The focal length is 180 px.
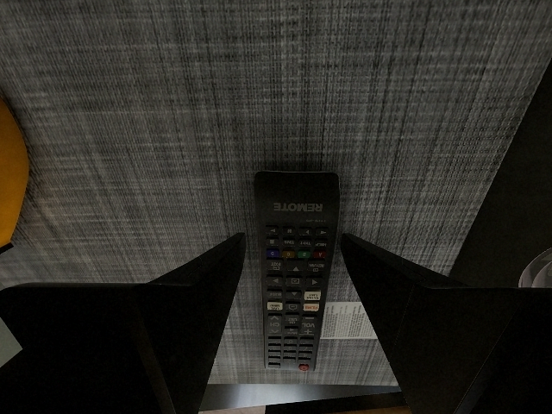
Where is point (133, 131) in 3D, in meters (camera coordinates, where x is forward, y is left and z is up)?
(0.094, 0.073, 0.039)

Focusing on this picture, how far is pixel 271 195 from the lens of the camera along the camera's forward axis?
89 mm

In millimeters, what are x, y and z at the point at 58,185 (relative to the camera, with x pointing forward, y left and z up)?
(107, 126, 12)

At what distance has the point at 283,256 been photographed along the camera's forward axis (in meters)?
0.100

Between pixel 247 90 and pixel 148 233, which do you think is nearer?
pixel 247 90

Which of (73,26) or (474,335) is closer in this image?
(474,335)

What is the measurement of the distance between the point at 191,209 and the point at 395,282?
0.351ft

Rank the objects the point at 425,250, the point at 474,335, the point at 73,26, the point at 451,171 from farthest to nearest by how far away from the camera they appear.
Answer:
the point at 425,250 → the point at 451,171 → the point at 73,26 → the point at 474,335

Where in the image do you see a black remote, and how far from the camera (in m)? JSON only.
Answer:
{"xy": [291, 279], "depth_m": 0.107}

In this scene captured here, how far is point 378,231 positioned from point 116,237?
0.169 meters

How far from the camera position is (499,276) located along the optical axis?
0.434 feet

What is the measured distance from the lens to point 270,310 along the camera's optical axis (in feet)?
0.397

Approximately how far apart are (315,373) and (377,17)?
0.869 feet

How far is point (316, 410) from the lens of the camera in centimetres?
32.0

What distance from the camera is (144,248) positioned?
12.4 centimetres

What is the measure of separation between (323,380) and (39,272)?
0.262 meters

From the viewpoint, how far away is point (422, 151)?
0.097 metres

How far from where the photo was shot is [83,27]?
0.078 meters
